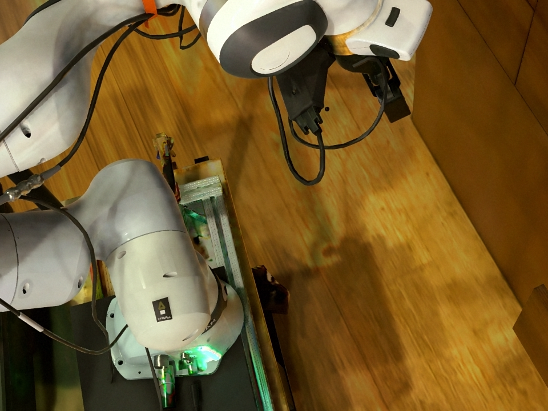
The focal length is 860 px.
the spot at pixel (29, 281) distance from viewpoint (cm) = 93
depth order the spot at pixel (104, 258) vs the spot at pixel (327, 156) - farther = spot at pixel (327, 156)
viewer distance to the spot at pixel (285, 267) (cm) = 222
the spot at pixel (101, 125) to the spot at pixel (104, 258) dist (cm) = 144
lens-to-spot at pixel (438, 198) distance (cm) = 223
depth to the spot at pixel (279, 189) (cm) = 230
